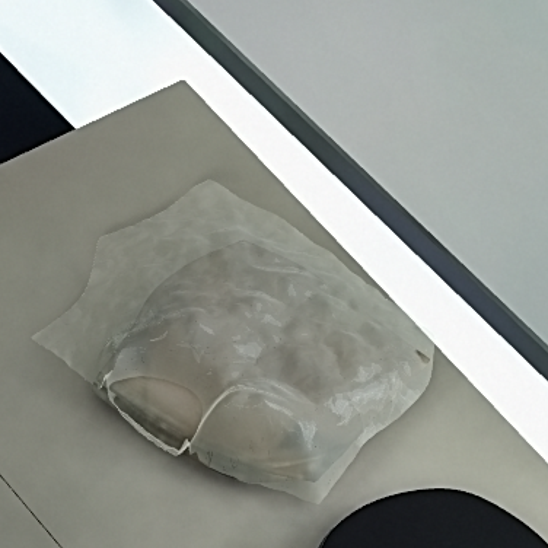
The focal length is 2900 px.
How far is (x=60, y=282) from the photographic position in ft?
8.23

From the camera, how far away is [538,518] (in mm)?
2401

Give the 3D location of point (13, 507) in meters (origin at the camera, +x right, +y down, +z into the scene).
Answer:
(-0.211, 0.189, 2.347)

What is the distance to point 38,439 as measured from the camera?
7.857 feet

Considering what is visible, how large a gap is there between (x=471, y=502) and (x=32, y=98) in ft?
2.99

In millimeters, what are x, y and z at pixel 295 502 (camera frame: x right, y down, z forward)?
(17, 188, 2383)

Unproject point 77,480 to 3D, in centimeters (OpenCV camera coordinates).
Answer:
(-16.0, 16.9, 237.3)

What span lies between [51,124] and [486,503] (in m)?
0.89

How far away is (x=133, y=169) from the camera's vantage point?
2603mm

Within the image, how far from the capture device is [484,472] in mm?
2425

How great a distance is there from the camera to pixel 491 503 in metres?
2.35

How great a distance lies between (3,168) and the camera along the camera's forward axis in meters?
2.59

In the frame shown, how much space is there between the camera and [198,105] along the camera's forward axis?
2.66m

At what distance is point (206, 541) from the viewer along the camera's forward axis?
234.7 cm
